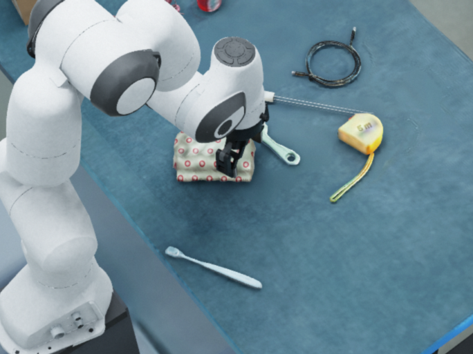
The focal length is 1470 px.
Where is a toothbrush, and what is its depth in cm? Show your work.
Location: (239, 278)
Edge pixels: (166, 249), (262, 286)
Apparent span = sqrt((262 - 166)**2 + (286 - 249)**2) = 103 px
True span ~ 18.7 cm
Depth = focal length * true span / apparent span = 1470 * 18.7 / 103 = 266.9 cm
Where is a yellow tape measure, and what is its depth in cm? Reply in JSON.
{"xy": [365, 134], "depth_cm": 270.8}
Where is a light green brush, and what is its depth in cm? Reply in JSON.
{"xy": [276, 147], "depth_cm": 273.9}
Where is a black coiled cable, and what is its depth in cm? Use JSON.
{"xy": [308, 65], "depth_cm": 282.4}
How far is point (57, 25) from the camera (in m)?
2.060
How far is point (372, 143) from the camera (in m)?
2.699
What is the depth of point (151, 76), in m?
2.043
